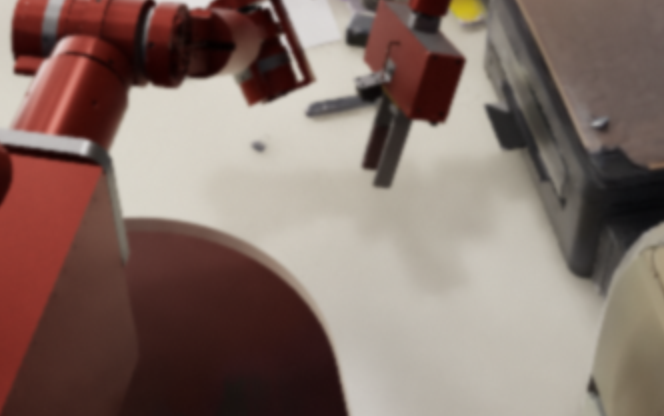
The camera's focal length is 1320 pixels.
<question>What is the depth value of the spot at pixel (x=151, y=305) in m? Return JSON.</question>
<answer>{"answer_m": 2.37}</answer>
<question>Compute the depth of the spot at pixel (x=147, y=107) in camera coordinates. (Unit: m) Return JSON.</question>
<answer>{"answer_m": 1.64}</answer>
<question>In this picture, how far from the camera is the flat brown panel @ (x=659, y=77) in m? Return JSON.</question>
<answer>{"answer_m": 1.42}</answer>
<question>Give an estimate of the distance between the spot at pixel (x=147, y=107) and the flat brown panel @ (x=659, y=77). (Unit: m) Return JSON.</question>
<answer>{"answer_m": 0.61}</answer>
